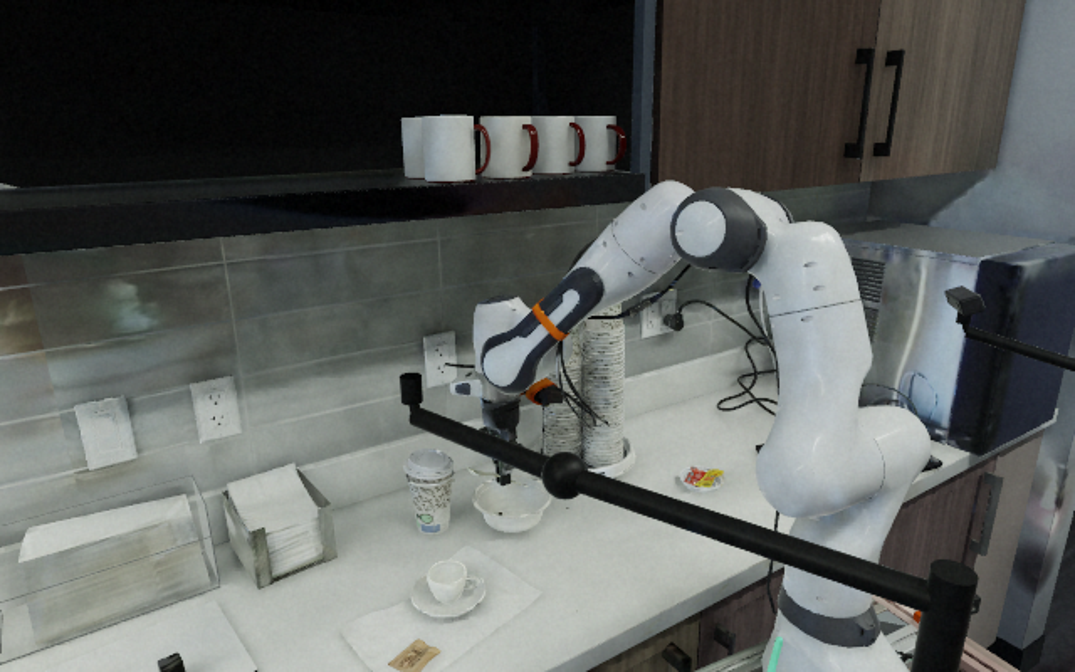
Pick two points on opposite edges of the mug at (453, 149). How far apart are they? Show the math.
Real size ≈ 9.9 cm
Opposite edges: (423, 149), (490, 149)
Size in the image = 490 - 423 = 67 px
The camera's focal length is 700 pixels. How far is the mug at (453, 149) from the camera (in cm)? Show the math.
Distance = focal length * real size / size in the image = 700 * 9.9 / 67 = 103.4 cm
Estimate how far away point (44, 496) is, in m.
1.122
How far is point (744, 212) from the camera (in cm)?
84.6
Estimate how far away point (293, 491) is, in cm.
126.8
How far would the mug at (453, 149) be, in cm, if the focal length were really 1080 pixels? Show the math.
Distance = focal length * real size / size in the image = 1080 * 9.9 / 67 = 159.6 cm
